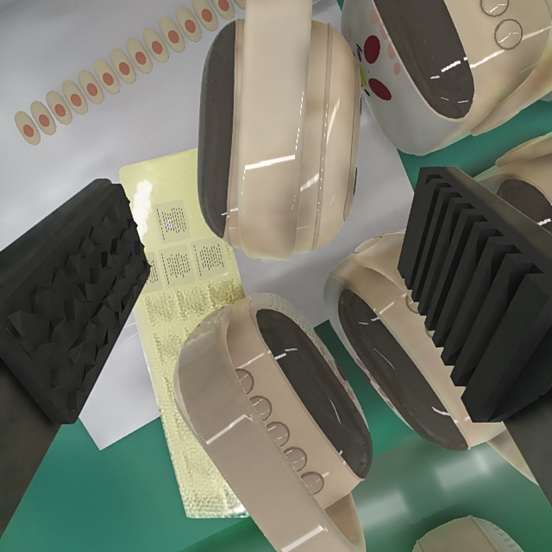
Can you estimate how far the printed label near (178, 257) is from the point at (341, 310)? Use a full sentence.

In the real scene, the point at (341, 310) and the printed label near (178, 257) are separated by 4.7 inches, point to point.

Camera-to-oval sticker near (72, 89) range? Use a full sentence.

Looking through the camera, the oval sticker near (72, 89) is about 8.7 inches away.

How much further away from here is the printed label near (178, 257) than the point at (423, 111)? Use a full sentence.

The depth gap between the point at (423, 111) and the farther printed label near (178, 257) is 2.5 inches.

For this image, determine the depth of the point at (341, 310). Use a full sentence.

The point at (341, 310) appears at a camera distance of 6.0 inches.

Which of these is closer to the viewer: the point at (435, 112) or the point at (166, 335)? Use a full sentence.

The nearer to the camera, of the point at (435, 112) and the point at (166, 335), is the point at (435, 112).

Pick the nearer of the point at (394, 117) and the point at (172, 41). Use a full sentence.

Of the point at (172, 41) and the point at (394, 117), the one nearer the lens is the point at (394, 117).

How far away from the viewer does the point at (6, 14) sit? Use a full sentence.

Seen from the camera, the point at (6, 14) lies at a depth of 8.7 inches.

